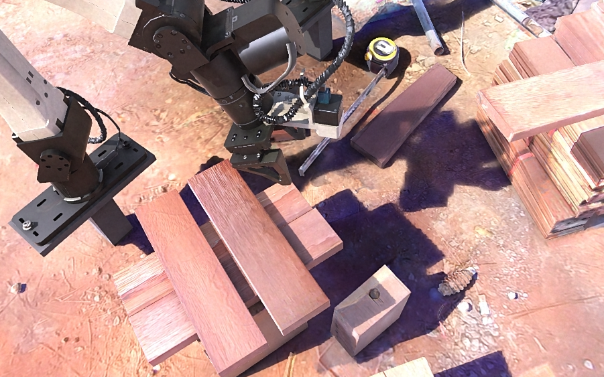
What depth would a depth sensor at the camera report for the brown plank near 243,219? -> ~0.667 m
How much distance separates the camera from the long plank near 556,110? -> ~0.534 m
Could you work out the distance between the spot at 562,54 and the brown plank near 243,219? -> ~0.561 m
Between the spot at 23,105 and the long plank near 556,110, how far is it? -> ~0.585 m
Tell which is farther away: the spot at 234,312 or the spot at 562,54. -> the spot at 562,54
